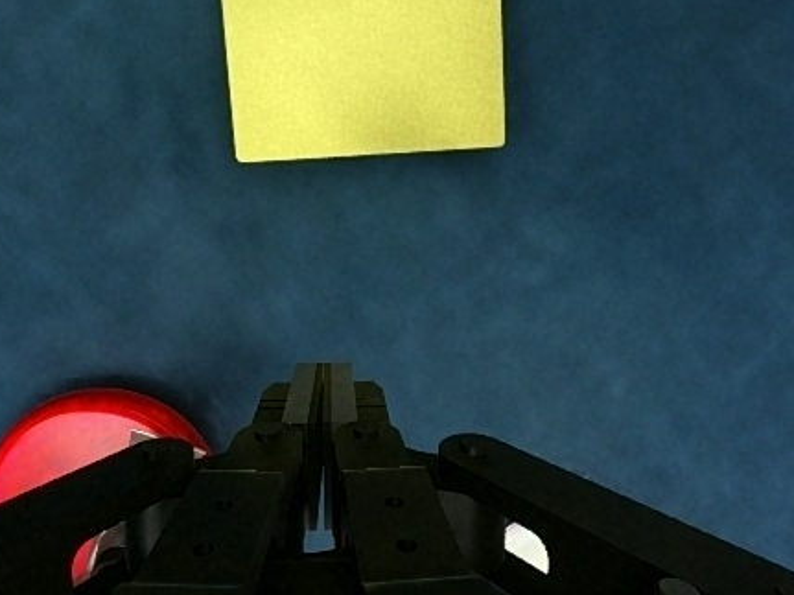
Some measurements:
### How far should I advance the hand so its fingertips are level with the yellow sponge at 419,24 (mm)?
86mm along the approach axis.

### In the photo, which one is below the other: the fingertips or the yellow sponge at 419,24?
The fingertips appear below the yellow sponge at 419,24 in the photo.

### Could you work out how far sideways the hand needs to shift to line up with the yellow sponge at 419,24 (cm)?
3.2cm to the right, roughly.

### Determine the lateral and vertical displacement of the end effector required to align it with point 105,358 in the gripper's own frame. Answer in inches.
It's 3.7in to the left and 1.0in down.

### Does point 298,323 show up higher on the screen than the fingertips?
Yes.

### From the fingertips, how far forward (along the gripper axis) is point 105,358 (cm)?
Something like 11.1cm.

